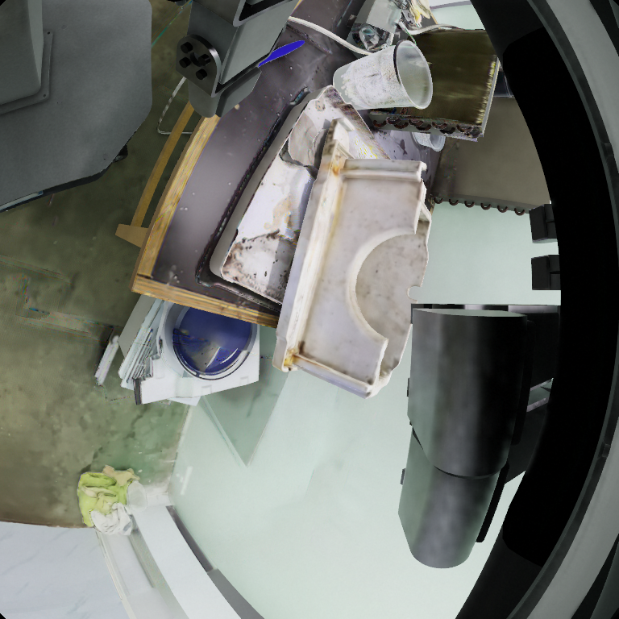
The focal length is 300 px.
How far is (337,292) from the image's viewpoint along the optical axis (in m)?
0.42

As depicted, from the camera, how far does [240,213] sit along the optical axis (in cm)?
32.8

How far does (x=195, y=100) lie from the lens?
0.10 meters

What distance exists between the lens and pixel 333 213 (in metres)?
0.42

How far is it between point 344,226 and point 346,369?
201 millimetres

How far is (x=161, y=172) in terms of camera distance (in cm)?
67.9

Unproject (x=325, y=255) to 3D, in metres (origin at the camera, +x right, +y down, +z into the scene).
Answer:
(0.023, -0.078, 0.431)

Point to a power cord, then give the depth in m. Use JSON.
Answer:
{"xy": [300, 21], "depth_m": 0.277}

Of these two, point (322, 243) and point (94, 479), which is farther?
point (94, 479)

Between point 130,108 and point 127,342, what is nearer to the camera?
point 130,108

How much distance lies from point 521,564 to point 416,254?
448 mm

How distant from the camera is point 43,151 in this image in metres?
0.36

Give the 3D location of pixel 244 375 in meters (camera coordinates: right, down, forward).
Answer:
(-0.194, 0.197, 0.866)

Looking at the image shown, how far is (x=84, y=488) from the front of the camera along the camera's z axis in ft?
2.91

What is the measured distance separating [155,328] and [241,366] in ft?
0.89

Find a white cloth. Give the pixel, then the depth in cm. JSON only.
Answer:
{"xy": [116, 519], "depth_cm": 91.5}

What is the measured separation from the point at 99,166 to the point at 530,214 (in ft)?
2.30

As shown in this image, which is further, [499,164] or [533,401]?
[499,164]

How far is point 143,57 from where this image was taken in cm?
42.3
